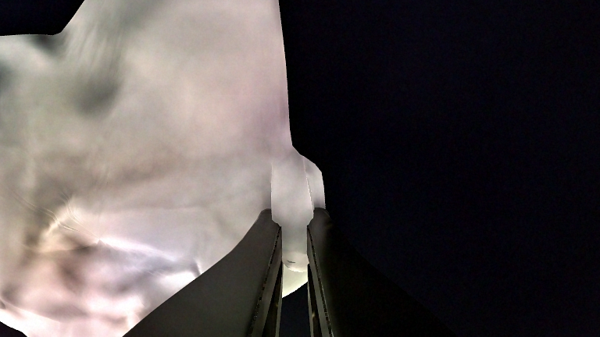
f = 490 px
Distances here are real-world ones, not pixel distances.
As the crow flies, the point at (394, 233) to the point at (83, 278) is 9.4 cm.
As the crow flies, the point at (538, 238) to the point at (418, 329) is 9.4 cm.
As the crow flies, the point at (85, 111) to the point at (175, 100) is 2.4 cm.
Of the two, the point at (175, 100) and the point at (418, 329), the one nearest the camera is the point at (418, 329).
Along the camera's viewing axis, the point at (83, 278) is 14.8 cm out.
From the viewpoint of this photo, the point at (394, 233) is 14.6 cm away.
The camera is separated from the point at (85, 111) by 12.4 cm.
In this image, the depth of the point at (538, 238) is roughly 14.5 cm.
